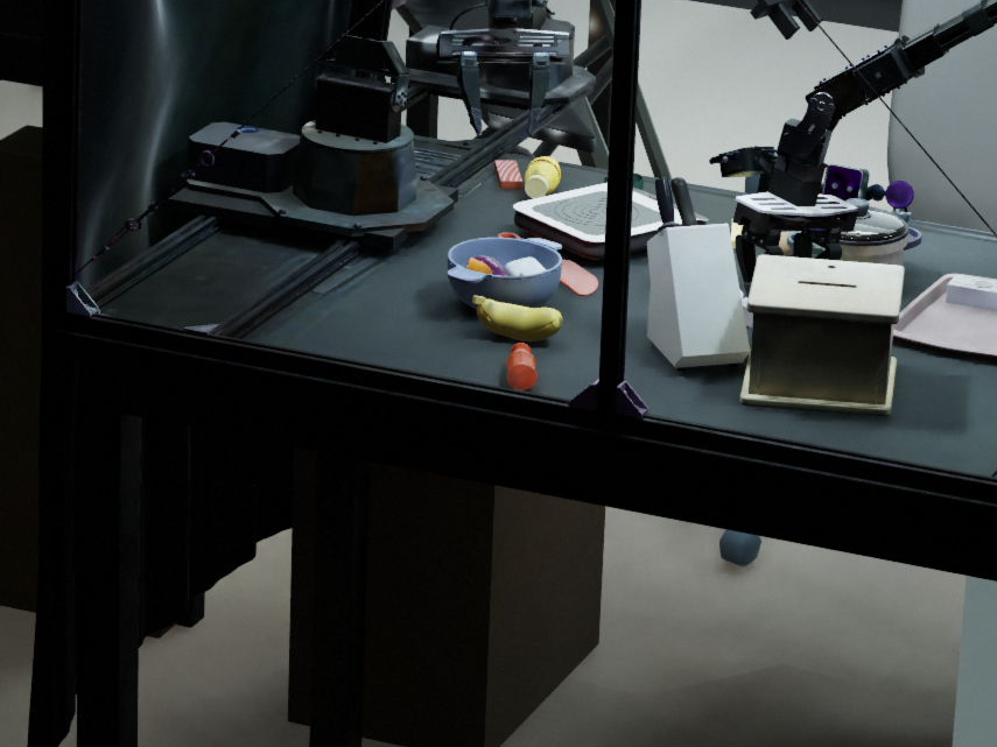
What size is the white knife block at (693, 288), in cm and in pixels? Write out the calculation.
Actual size ≈ 14.4 cm
Edge pixels: (688, 226), (700, 365)
Size in pixels = √((700 − 688)² + (365 − 226)²) = 140 px
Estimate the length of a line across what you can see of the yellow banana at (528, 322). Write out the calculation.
Actual size ≈ 8.9 cm
Edge pixels: (477, 314), (560, 328)
Size in pixels = √((560 − 477)² + (328 − 314)²) = 84 px
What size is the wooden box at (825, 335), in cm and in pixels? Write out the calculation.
Actual size ≈ 13.9 cm
Edge pixels: (752, 330), (891, 341)
Size in pixels = √((891 − 752)² + (341 − 330)²) = 139 px
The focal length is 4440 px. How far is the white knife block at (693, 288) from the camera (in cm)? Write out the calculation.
Distance from the camera = focal length × actual size ÷ size in pixels = 4440 × 14.4 ÷ 140 = 456.7 cm
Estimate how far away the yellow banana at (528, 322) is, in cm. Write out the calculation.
Distance from the camera = focal length × actual size ÷ size in pixels = 4440 × 8.9 ÷ 84 = 470.4 cm
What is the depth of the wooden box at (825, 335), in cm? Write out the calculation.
Distance from the camera = focal length × actual size ÷ size in pixels = 4440 × 13.9 ÷ 139 = 444.0 cm
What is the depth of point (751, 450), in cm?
433.3
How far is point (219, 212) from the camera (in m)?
4.86
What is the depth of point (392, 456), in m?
4.50
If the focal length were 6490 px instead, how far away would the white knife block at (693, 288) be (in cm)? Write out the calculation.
Distance from the camera = focal length × actual size ÷ size in pixels = 6490 × 14.4 ÷ 140 = 667.5 cm
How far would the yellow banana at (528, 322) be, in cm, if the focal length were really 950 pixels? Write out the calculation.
Distance from the camera = focal length × actual size ÷ size in pixels = 950 × 8.9 ÷ 84 = 100.7 cm
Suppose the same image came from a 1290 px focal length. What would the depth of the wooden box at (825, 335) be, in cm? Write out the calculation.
Distance from the camera = focal length × actual size ÷ size in pixels = 1290 × 13.9 ÷ 139 = 129.0 cm
